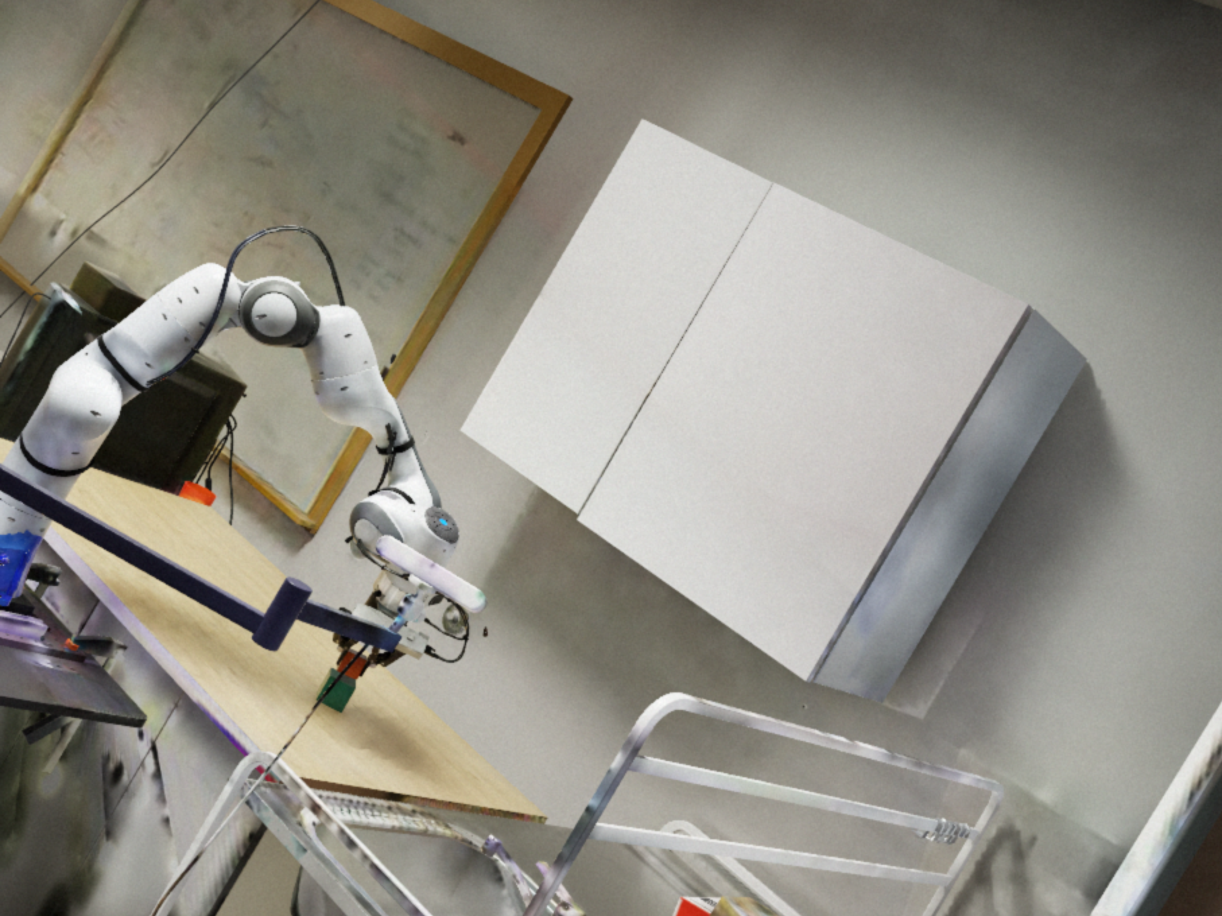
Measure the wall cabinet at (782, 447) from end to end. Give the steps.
Actual span ≈ 75.6 cm
Endpoints: (692, 600), (903, 244)
Span in pixels = √((903 − 692)² + (600 − 244)²) = 414 px
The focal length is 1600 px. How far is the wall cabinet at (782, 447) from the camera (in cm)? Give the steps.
Distance from the camera = focal length × actual span / span in pixels = 1600 × 75.6 / 414 = 292.2 cm
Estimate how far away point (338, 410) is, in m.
2.601
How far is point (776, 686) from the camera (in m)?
3.144
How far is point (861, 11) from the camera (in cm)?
350.8
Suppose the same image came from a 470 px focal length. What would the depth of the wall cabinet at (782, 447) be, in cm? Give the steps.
Distance from the camera = focal length × actual span / span in pixels = 470 × 75.6 / 414 = 85.8 cm
